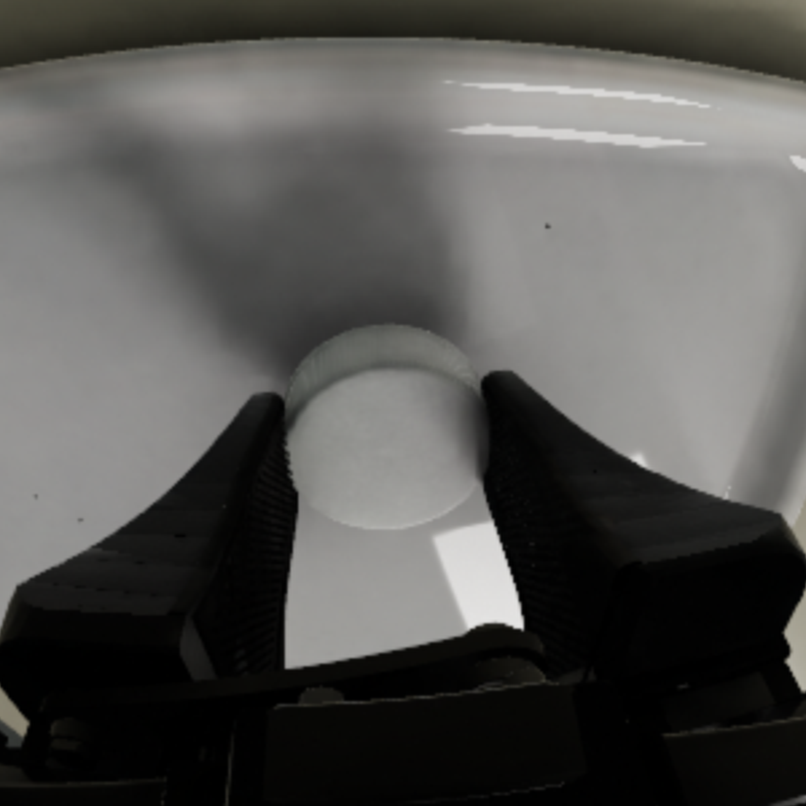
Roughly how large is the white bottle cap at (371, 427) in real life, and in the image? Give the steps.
True size ≈ 3.7 cm
Edge pixels: (282, 427), (488, 427)
Apparent size = 488 − 282 = 206 px
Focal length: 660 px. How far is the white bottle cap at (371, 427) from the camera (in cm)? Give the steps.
Distance = focal length × true size ÷ apparent size = 660 × 3.7 ÷ 206 = 11.9 cm
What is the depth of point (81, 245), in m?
0.12
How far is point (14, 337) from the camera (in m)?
0.13
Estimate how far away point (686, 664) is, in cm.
6.0
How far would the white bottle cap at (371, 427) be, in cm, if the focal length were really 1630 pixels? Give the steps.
Distance = focal length × true size ÷ apparent size = 1630 × 3.7 ÷ 206 = 29.3 cm
